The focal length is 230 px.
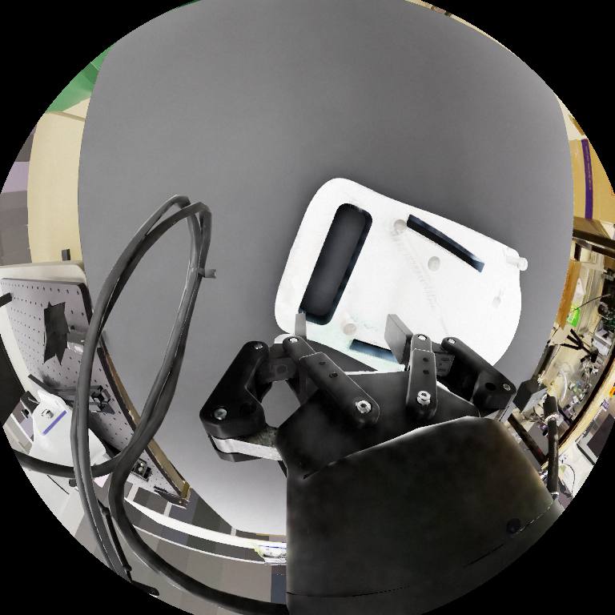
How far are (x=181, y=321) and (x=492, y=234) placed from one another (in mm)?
271

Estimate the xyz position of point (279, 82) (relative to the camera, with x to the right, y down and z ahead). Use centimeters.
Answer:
(-2.4, -19.0, 12.2)

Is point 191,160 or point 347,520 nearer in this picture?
point 347,520

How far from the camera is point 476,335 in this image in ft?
0.628

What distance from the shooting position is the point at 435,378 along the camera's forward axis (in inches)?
3.17

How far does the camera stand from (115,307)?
0.193 m

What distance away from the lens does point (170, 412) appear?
25.1 centimetres

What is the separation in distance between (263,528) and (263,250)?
849mm

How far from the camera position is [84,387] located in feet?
0.069

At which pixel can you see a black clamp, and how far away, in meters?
[521,400], 0.249 meters

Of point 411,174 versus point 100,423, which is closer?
point 411,174

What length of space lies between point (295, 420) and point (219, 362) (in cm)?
17.1

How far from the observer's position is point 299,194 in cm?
16.2

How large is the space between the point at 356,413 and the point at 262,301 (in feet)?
0.477

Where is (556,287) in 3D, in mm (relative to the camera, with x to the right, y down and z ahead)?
(387, -32, 194)

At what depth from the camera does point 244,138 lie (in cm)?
14.2

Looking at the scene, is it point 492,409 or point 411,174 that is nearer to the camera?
point 492,409

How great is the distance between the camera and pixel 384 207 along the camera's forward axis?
148mm
